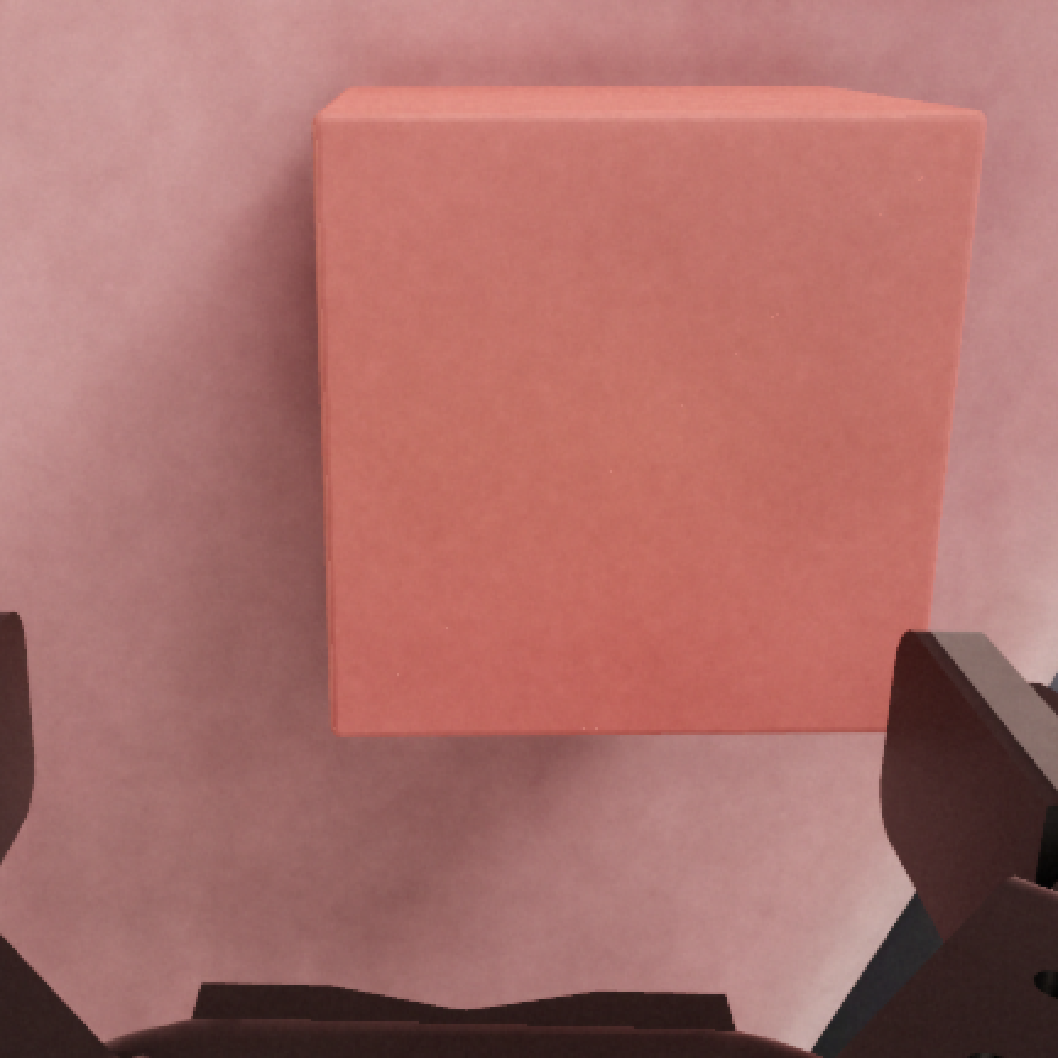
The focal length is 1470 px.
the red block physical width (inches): 2.8
